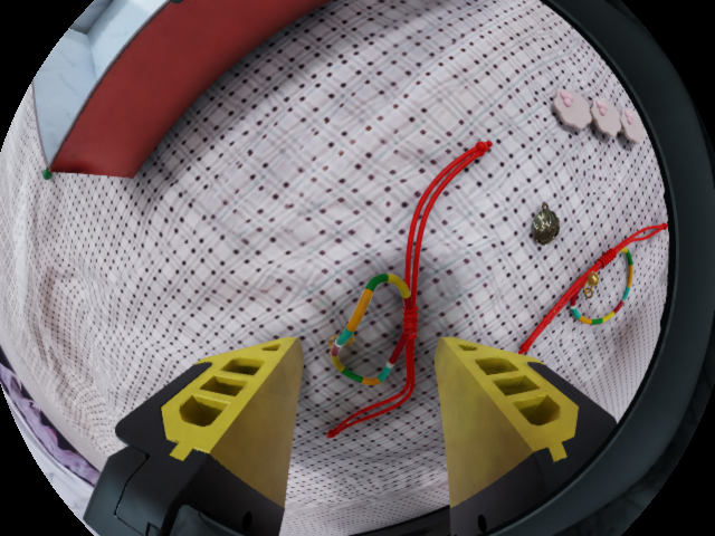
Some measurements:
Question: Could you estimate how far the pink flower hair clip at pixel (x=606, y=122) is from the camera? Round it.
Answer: Around 6 centimetres.

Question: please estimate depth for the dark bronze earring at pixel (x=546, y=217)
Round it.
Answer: Around 8 centimetres.

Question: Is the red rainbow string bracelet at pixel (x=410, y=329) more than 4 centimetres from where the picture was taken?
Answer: Yes.

